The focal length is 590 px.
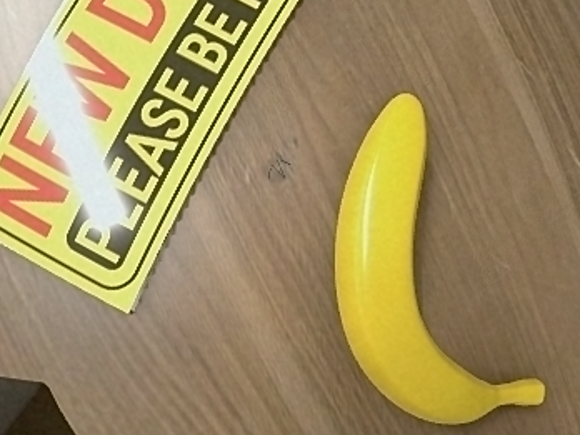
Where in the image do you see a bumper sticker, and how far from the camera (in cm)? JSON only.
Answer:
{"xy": [74, 132], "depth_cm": 25.9}

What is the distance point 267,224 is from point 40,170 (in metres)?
0.11

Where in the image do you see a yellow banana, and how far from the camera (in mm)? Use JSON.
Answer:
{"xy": [375, 332], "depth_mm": 241}

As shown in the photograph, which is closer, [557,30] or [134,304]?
[134,304]

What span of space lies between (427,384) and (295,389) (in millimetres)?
64

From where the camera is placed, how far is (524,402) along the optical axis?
26.6 centimetres

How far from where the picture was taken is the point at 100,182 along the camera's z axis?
0.26 meters

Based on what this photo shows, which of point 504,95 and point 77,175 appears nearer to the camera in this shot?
point 77,175

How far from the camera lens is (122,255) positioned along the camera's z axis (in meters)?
0.26

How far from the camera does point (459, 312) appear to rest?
11.03 inches

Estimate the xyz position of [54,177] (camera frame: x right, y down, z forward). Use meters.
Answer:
(-0.110, -0.019, 0.258)

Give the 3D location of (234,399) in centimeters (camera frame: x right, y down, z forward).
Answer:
(-2.8, 8.5, 26.7)

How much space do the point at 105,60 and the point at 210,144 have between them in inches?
2.57

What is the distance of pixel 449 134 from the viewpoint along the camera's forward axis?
28.2 centimetres

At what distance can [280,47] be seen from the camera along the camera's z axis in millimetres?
274

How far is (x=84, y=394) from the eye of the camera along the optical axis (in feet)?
0.85

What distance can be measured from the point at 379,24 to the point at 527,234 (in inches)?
5.20

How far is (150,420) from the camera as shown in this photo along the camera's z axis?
26.3 centimetres
